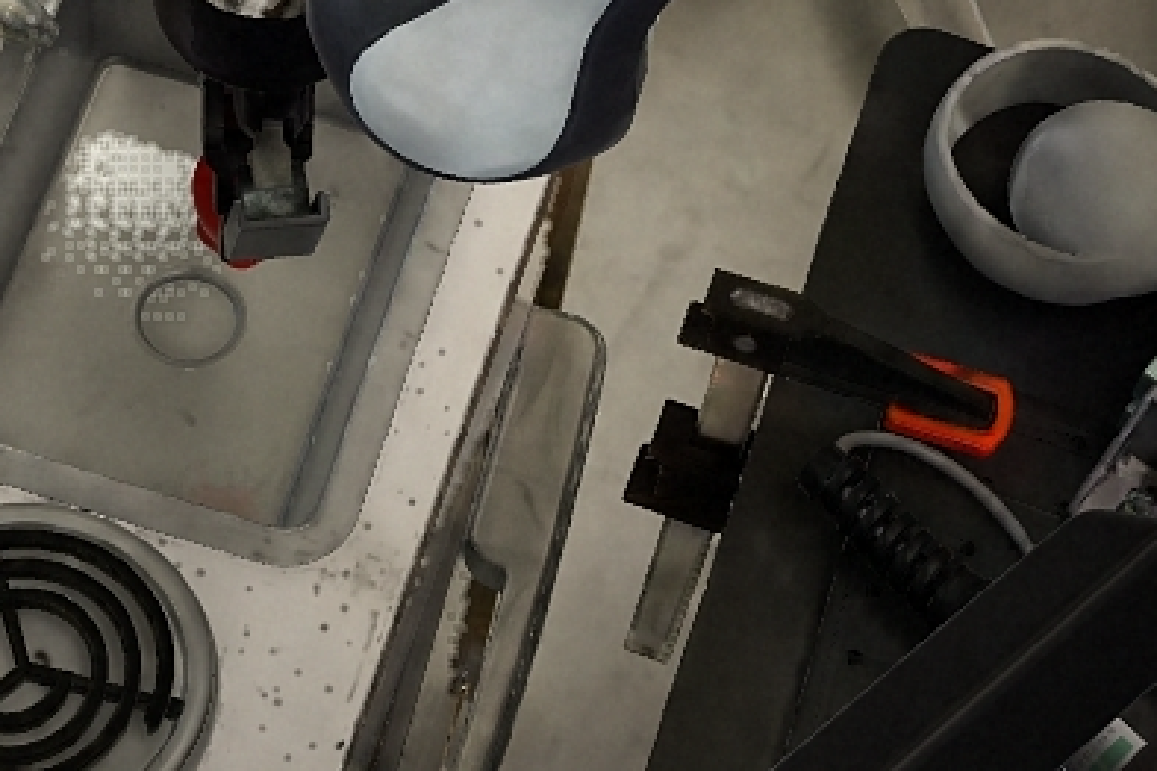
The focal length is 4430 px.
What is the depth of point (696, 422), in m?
1.483
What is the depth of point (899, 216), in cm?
149.2
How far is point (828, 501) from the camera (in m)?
1.391
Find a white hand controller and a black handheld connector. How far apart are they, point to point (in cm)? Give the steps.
White hand controller: at (1076, 248), depth ≈ 145.4 cm
Black handheld connector: at (958, 587), depth ≈ 136.7 cm
Gap in the image plane ≈ 11.6 cm
Depth gap = 145.4 − 136.7 = 8.7 cm
Total distance = √(gap in the image plane² + depth gap²) = √(11.6² + 8.7²) = 14.5 cm
